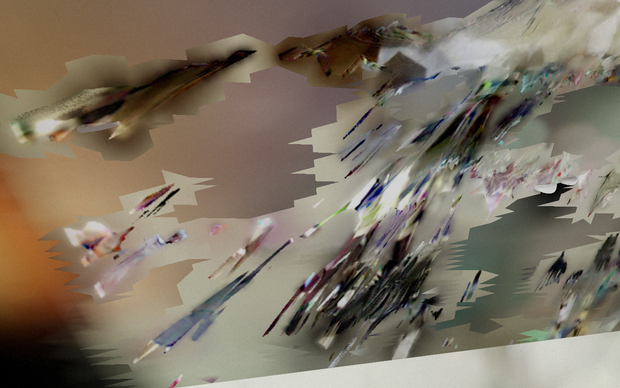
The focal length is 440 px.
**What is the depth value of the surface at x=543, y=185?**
4.1 feet

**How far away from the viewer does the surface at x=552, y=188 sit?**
4.1 feet

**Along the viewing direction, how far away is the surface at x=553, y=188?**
4.1 feet

